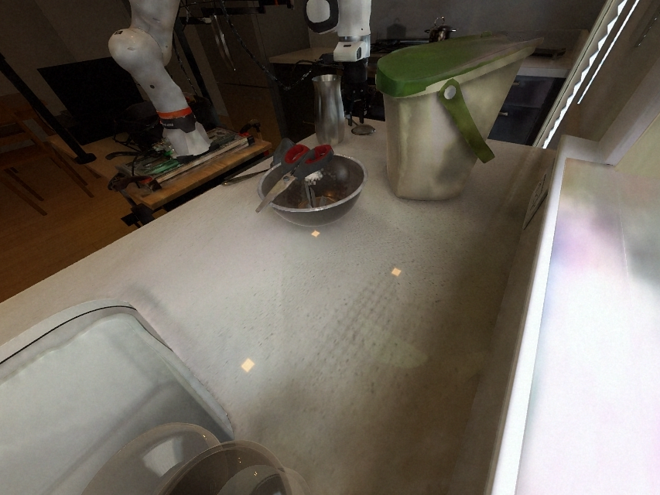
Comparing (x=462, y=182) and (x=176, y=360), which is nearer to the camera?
(x=176, y=360)

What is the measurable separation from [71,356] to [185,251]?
8.33 inches

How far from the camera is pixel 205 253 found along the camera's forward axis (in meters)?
0.43

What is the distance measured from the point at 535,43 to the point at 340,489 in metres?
0.52

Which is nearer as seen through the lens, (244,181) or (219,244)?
(219,244)

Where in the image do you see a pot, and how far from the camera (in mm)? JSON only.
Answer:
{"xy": [443, 34], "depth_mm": 1607}

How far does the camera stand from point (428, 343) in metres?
0.28

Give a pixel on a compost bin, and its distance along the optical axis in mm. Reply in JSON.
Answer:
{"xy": [449, 113], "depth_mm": 319}

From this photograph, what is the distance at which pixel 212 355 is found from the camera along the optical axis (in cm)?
29.9

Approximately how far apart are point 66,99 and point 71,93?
3.7 cm

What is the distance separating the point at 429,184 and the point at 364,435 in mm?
396

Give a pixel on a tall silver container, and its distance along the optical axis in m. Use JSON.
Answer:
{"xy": [328, 96], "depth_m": 0.608}

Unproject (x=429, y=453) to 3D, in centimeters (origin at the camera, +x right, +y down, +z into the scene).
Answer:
(9.3, 18.9, 20.8)

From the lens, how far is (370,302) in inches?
12.70

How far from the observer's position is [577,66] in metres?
1.11

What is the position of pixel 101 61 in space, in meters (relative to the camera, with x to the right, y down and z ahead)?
(-1.114, -0.915, 1.249)

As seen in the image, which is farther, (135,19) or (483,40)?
(135,19)

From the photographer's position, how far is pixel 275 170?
1.551 feet

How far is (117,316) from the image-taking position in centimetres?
39.8

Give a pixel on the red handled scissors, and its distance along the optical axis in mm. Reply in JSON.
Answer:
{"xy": [302, 162], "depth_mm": 447}

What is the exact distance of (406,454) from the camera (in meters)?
0.21
